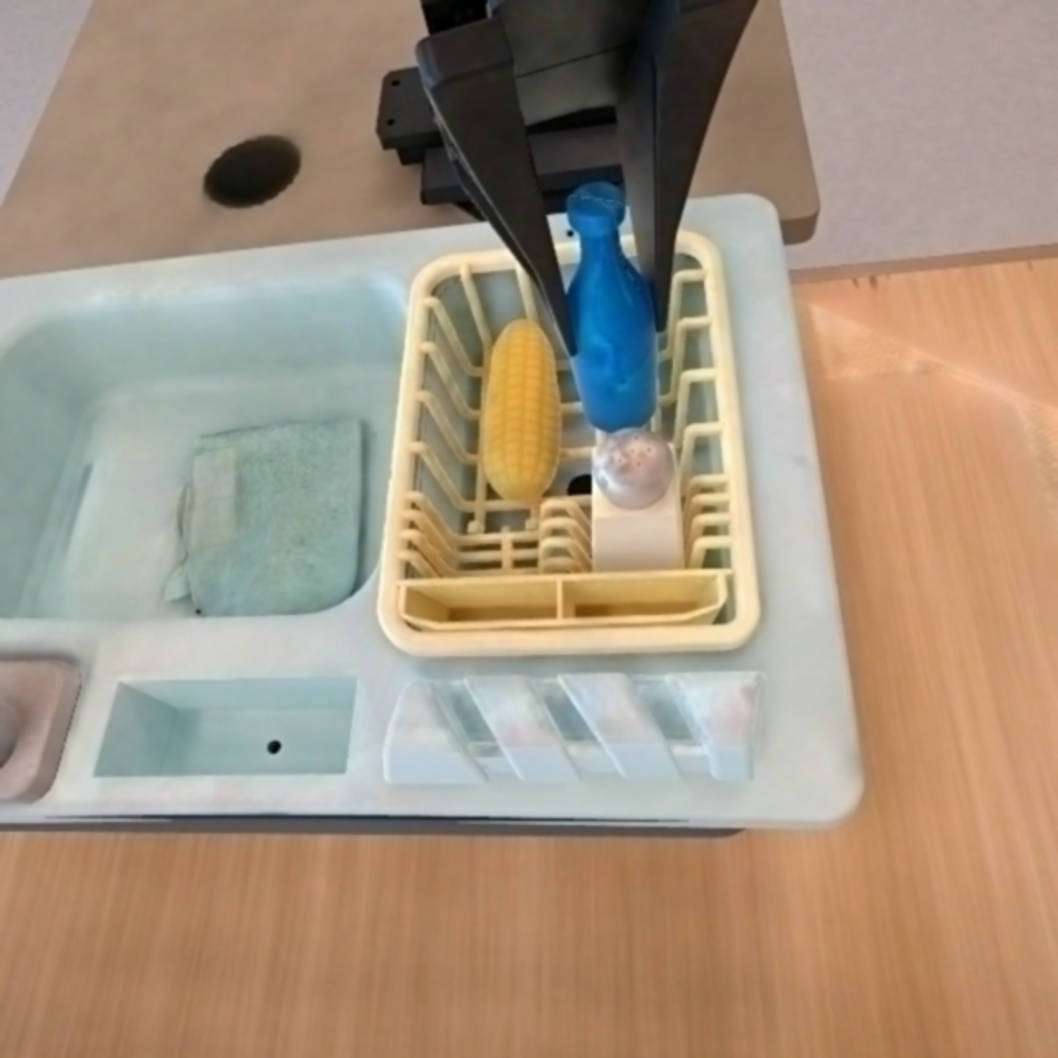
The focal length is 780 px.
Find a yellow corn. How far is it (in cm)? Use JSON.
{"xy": [534, 440], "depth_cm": 32.0}
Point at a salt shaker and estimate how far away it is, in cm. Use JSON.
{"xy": [619, 534], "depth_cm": 26.4}
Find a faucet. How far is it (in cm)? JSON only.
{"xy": [28, 681], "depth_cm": 28.2}
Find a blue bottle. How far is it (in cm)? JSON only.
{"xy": [607, 382], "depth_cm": 28.5}
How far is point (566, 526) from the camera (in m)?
0.292
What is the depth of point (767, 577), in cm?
26.4
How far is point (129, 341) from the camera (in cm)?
39.8
